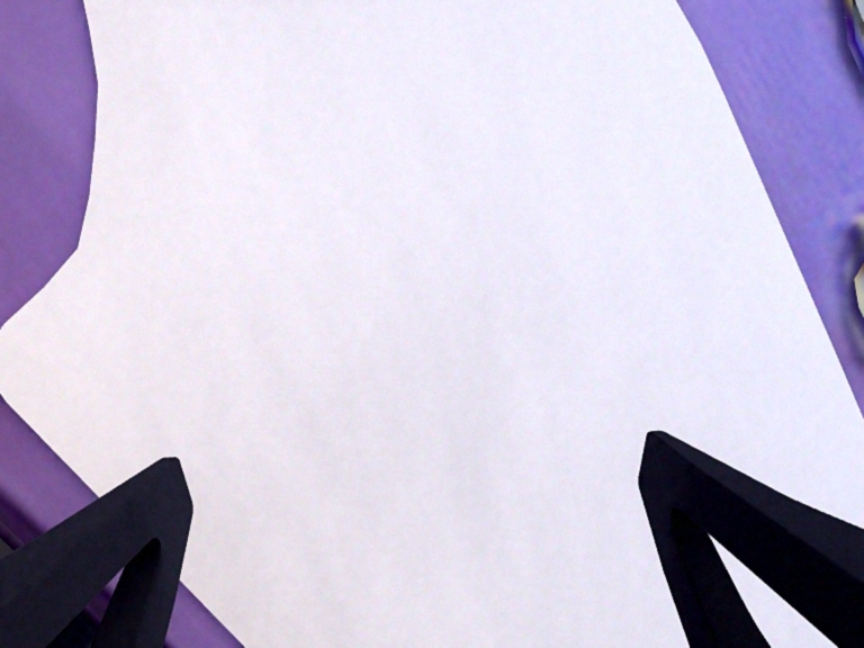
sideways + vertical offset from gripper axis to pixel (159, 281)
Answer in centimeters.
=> left by 9.3 cm, down by 1.2 cm
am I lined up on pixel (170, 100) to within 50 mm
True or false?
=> false
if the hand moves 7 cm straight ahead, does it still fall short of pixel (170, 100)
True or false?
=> true
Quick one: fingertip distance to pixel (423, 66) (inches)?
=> about 6.2 in
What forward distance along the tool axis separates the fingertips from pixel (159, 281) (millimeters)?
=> about 116 mm
